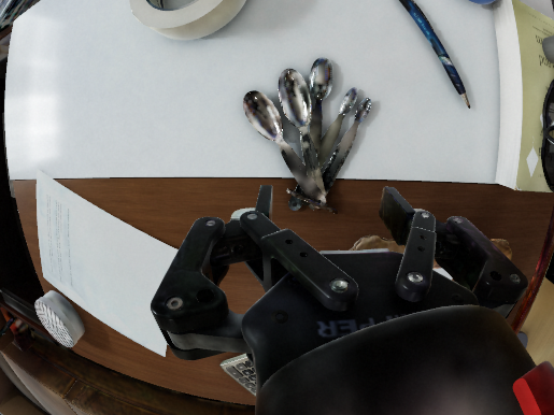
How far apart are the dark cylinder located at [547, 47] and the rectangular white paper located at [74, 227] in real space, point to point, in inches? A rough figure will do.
roughly 24 inches
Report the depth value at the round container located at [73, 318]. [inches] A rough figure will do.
Close to 13 inches.
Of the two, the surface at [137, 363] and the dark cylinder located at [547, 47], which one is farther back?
It would be the surface at [137, 363].
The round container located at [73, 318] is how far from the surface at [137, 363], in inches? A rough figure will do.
6 inches or so.
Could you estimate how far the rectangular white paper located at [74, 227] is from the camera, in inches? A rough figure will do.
Around 12 inches.
